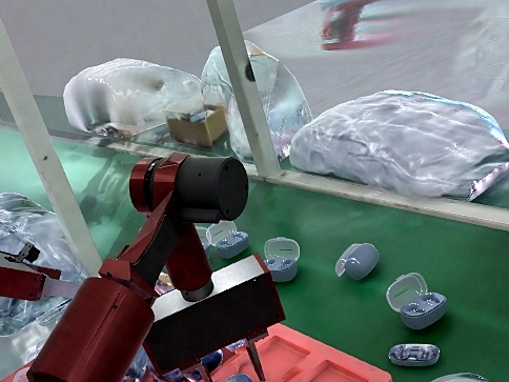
the open earbud case @ x=418, y=306, width
=> around 0.07 metres
What is the depth value of the open earbud case @ x=418, y=306?
=> around 0.95 metres
